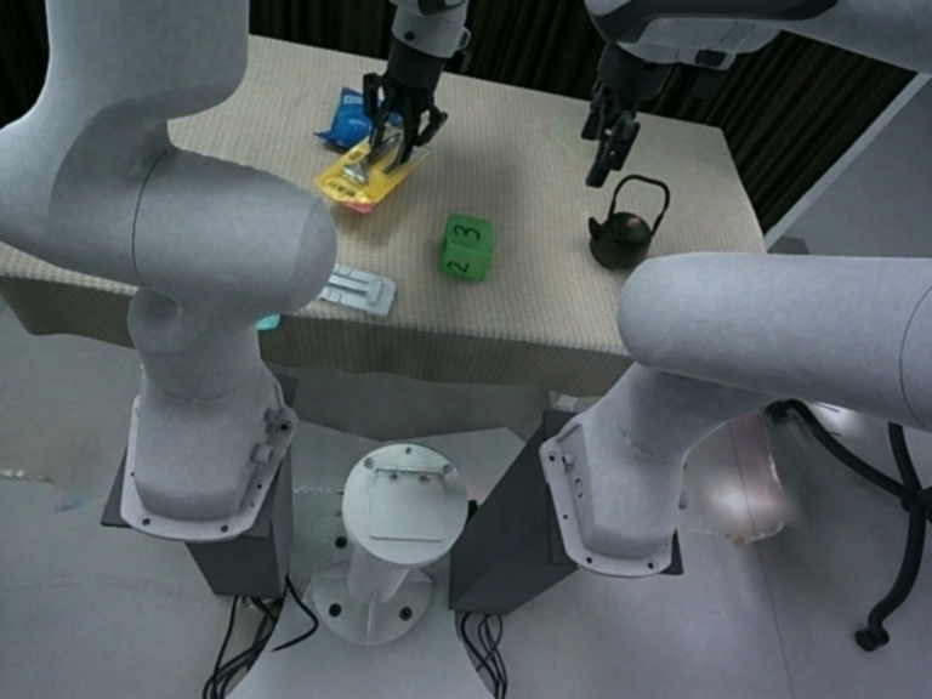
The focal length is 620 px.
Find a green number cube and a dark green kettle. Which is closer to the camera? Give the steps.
Green number cube: at (465, 246), depth ≈ 89.8 cm
Dark green kettle: at (606, 242), depth ≈ 100.1 cm
Comparison: 89.8 < 100.1
Closer to the camera: green number cube
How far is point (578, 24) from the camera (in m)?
1.525
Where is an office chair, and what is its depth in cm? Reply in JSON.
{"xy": [874, 632], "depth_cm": 152.5}
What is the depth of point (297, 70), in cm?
112.5
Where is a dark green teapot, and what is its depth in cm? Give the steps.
Pixel: (625, 228)
Edge pixels: (612, 219), (649, 237)
Apparent size = √((649 − 612)² + (237 − 219)²) = 41 px
Actual size ≈ 6.5 cm
Distance = focal length × actual size ÷ apparent size = 620 × 6.5 ÷ 41 = 98.3 cm
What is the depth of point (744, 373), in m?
0.481
